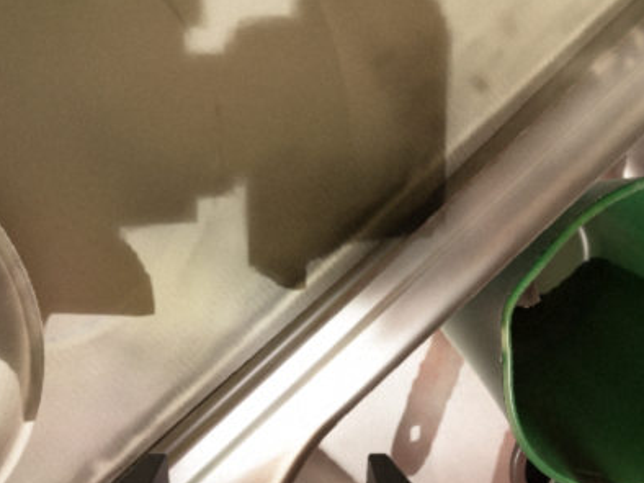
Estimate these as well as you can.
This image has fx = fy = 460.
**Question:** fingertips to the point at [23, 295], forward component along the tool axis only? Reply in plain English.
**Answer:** The approach-axis offset between the TCP and the point at [23, 295] is 1.1 cm.

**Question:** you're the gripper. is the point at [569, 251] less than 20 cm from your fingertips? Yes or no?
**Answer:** no

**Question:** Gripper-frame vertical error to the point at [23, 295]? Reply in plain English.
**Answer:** In the gripper's frame, the point at [23, 295] sits relative to its pointing line, up or down, at 3.7 cm up.

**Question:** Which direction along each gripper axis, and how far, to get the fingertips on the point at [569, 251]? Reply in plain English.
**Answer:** The fingertips will meet the point at [569, 251] after a gripper-frame move of 18.9 cm right, 1.8 cm down and 20.6 cm forward.

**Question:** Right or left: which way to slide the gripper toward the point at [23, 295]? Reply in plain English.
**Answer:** To reach the point at [23, 295], the hand has to go left.

